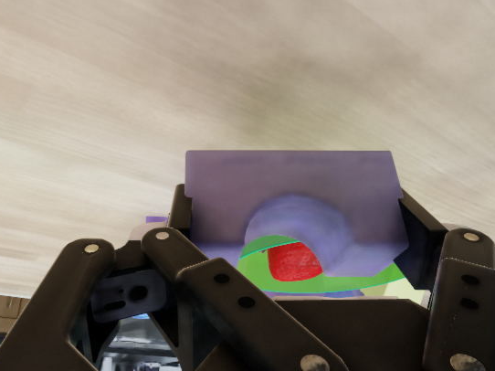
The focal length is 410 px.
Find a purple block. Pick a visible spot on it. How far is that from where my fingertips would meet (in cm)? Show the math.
Where the fingertips would meet: at (282, 197), depth ≈ 16.8 cm
Purple block: at (335, 189), depth ≈ 14.5 cm
Forward = object depth - fingertip depth = 14.5 - 16.8 = -2.3 cm
Right of the fingertips ≈ 1.4 cm
Down from the fingertips ≈ -0.4 cm
Straight-line distance = sqrt(forward^2 + right^2 + down^2) = sqrt((-2.3)^2 + 1.4^2 + (-0.4)^2) = 2.7 cm
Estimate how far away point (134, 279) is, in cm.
11.0
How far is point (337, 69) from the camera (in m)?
0.17
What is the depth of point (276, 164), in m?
0.15
